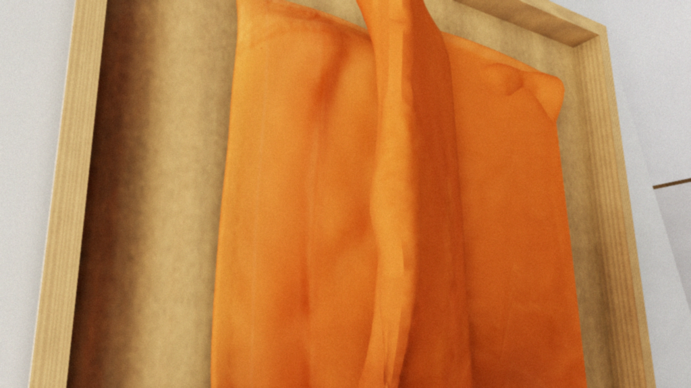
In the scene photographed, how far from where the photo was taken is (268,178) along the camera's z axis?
0.574 ft

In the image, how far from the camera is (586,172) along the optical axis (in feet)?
0.96

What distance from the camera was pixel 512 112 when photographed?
0.24 m

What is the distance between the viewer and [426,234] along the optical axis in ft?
0.44

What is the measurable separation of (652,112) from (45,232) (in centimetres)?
35.9

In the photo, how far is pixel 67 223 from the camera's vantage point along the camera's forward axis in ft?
0.45

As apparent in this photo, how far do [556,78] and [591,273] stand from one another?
105 millimetres

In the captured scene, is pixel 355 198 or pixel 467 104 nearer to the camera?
pixel 355 198

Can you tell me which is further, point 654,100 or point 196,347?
point 654,100

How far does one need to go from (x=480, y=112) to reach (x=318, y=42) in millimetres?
79

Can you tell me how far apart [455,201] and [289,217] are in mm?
60

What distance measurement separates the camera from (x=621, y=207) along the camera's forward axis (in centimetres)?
27.3

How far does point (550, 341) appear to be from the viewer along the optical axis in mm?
224

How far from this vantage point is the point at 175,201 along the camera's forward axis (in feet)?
0.56

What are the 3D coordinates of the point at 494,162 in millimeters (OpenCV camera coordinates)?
(64, -14, 222)

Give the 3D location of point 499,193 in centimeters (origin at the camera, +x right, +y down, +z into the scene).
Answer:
(6.5, 0.0, 21.9)

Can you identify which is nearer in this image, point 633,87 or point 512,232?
point 512,232
